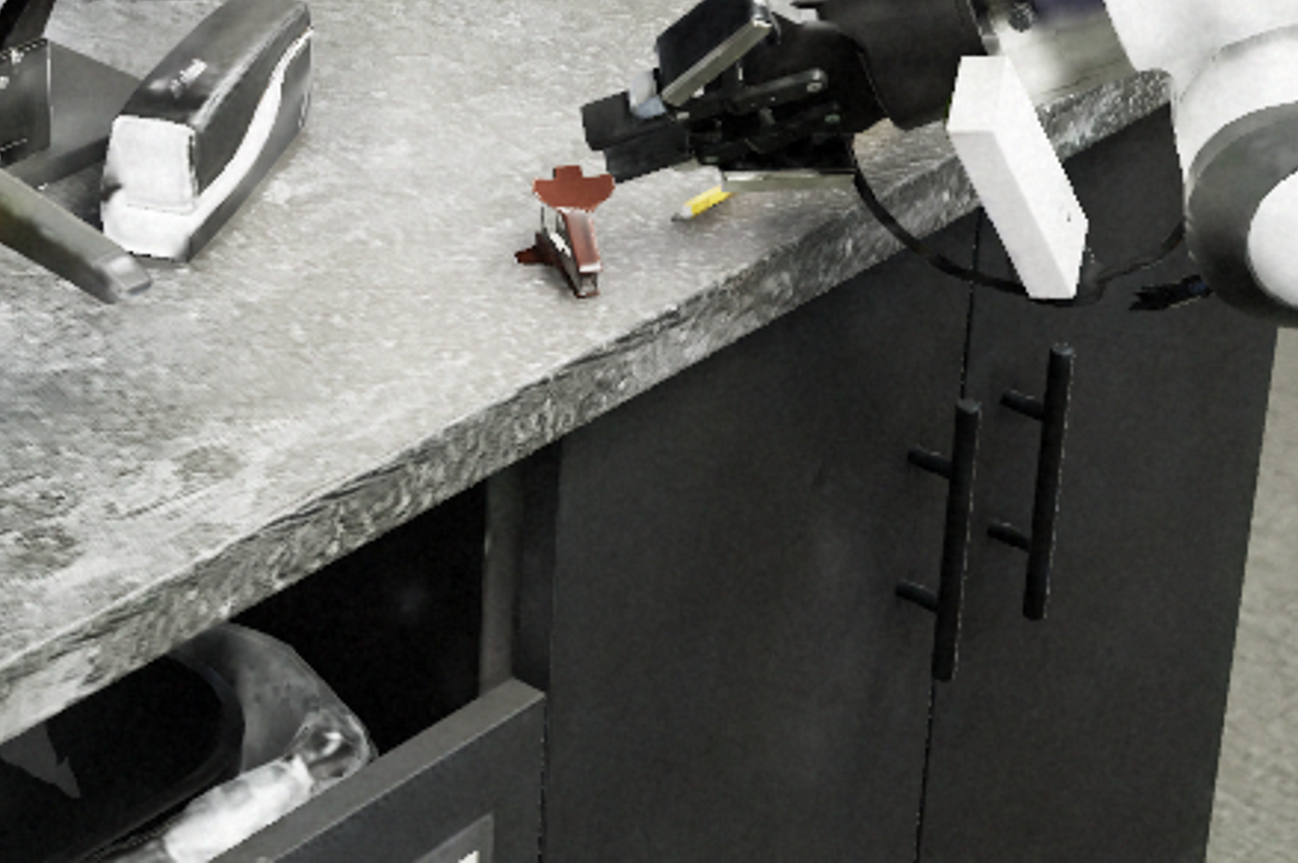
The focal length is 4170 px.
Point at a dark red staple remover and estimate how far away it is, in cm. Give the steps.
Pixel: (578, 246)
Edges: (557, 271), (572, 165)
Size in the image = sqrt((572 - 557)^2 + (271 - 165)^2) = 107 px
Actual size: about 4.7 cm
Depth = focal length * actual size / size in the image = 4170 * 4.7 / 107 = 183.2 cm
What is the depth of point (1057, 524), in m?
2.167
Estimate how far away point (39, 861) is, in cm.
201.0
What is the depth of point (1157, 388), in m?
2.200
